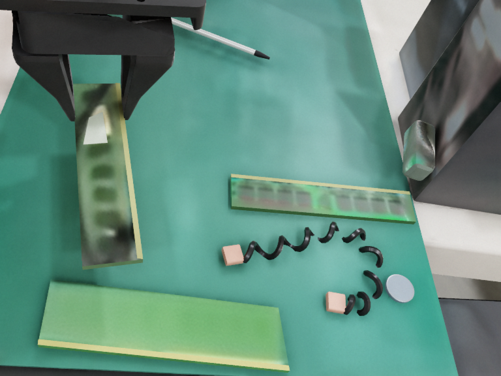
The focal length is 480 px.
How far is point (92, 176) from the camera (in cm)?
27.2
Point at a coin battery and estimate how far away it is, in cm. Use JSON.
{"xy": [402, 294], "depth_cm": 31.5}
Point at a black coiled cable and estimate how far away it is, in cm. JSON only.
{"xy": [229, 254], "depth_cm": 30.0}
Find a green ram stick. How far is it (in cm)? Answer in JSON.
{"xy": [104, 149], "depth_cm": 28.5}
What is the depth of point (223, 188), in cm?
33.9
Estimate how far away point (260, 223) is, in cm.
32.8
